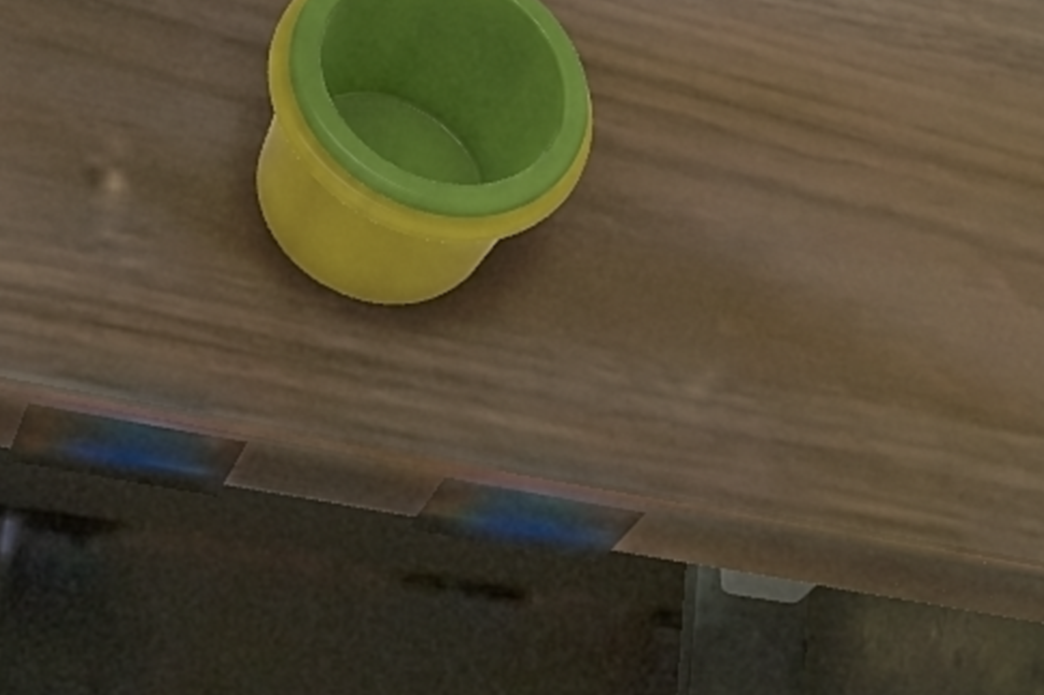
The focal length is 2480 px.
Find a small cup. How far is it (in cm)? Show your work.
Location: (418, 31)
Opposite edges: (298, 13), (578, 153)
Span in the image = √((578 − 298)² + (153 − 13)²) = 313 px
True span ≈ 5.0 cm
Distance = focal length × true span ÷ span in the image = 2480 × 5.0 ÷ 313 = 39.6 cm
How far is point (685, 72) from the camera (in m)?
0.471
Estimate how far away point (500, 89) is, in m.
0.425
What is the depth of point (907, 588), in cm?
45.4
